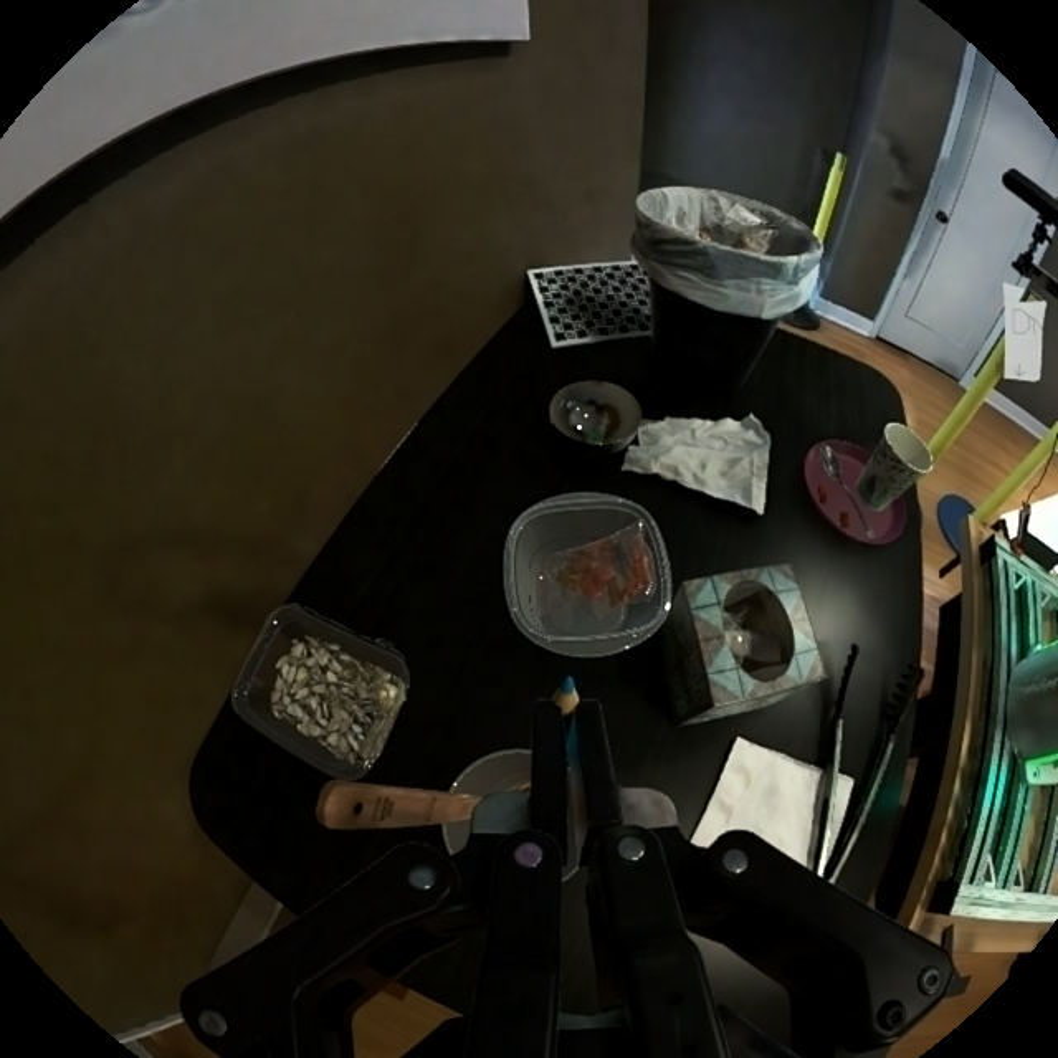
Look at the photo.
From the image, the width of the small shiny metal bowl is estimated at 123mm.
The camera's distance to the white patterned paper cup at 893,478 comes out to 473mm.
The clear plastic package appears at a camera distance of 440mm.
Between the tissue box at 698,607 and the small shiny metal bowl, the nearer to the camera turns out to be the tissue box.
